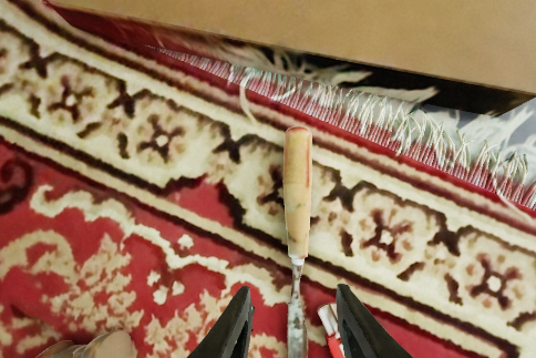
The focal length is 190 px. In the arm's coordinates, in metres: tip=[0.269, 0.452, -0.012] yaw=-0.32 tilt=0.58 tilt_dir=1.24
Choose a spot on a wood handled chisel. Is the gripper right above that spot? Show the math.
Wood handled chisel: pixel (300, 206)
Where the gripper would land: (290, 258)
Offset right in the picture ≈ 0.010 m
Offset up in the picture ≈ 0.049 m
Picture right, in the arm's axes = (cos(yaw), sin(yaw)) = (cos(-0.32), sin(-0.32)) = (0.949, -0.315)
Picture up, in the arm's axes = (-sin(yaw), cos(yaw)) = (0.315, 0.949)
Move = offset right × picture right + offset up × picture up = 0.010 × (0.949, -0.315) + 0.049 × (0.315, 0.949) = (0.025, 0.043) m
New position = tip + move = (0.269, 0.452) + (0.025, 0.043) = (0.294, 0.495) m
Distance to move = √(0.025² + 0.043²) = 0.050 m
Lined up (within 0.02 m)? 0.050 ≥ 0.02, so no
